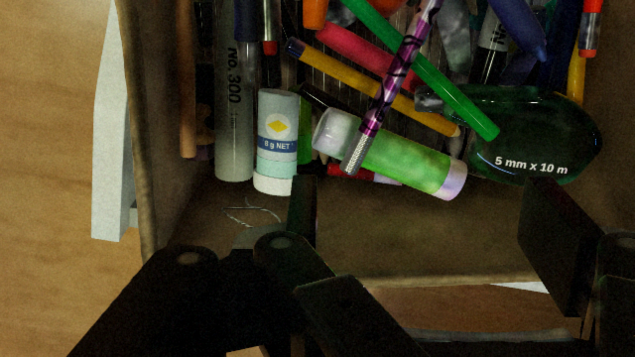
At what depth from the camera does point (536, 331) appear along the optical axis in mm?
98

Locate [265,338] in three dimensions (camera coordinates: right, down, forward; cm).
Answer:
(-1.1, 3.4, 12.2)

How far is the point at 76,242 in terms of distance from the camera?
0.87 meters

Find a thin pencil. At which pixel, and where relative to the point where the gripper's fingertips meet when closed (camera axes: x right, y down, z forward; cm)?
[403,59], offset (0.4, -5.4, 5.5)

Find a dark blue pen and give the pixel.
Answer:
(518, 25)

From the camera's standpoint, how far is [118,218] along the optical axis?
309mm

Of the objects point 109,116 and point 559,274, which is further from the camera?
point 109,116

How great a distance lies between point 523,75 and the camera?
25.7 centimetres

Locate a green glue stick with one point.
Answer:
(415, 164)

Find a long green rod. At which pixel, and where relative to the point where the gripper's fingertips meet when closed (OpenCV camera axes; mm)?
[442,85], offset (22, -45, 65)

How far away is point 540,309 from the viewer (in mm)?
902

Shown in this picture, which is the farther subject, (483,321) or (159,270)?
(483,321)

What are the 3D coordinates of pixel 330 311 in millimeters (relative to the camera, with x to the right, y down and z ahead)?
(2, 21, 92)

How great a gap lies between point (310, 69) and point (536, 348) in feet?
0.67

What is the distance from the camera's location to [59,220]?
853 millimetres

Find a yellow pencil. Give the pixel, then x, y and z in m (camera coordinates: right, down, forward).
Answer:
[349, 75], at (0.014, -0.046, 0.258)

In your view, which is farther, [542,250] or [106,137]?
[106,137]

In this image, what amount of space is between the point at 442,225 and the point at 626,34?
0.366 ft

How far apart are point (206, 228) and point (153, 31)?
91mm

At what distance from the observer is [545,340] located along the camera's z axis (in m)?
0.10

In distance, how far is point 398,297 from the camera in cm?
89.8

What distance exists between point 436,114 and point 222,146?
4.05 inches
